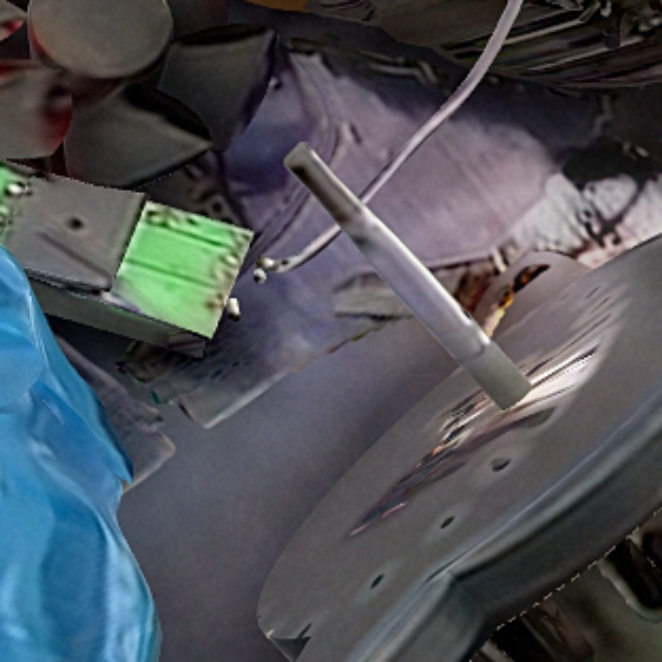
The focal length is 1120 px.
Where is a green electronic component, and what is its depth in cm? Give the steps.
Pixel: (111, 263)
Opposite edges: (82, 323), (121, 190)
Size in pixels = sqrt((121 - 82)^2 + (323 - 190)^2) = 139 px
Real size ≈ 3.1 cm
Depth = focal length * real size / size in pixels = 1120 * 3.1 / 139 = 25.0 cm
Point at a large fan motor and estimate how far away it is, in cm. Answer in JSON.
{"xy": [620, 534], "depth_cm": 15.2}
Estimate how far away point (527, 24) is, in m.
0.264
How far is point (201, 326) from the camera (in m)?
0.241
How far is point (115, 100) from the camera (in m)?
0.259
